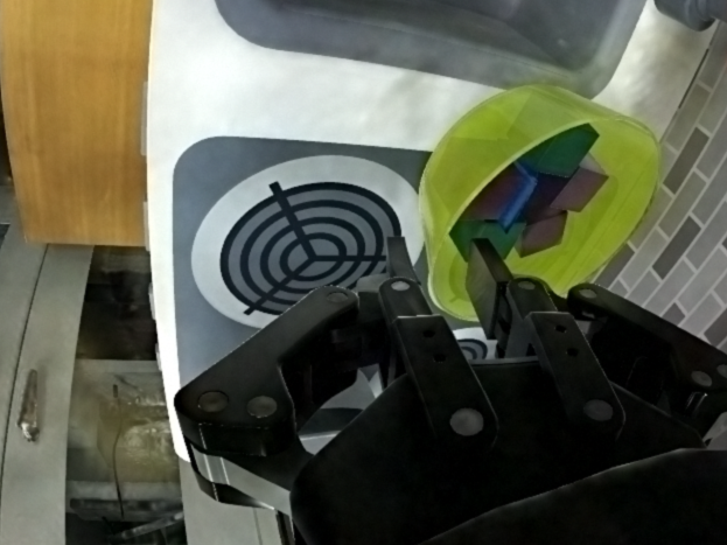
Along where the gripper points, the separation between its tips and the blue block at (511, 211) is 22 millimeters.
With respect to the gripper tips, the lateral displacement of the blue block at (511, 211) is 37 millimeters to the right.
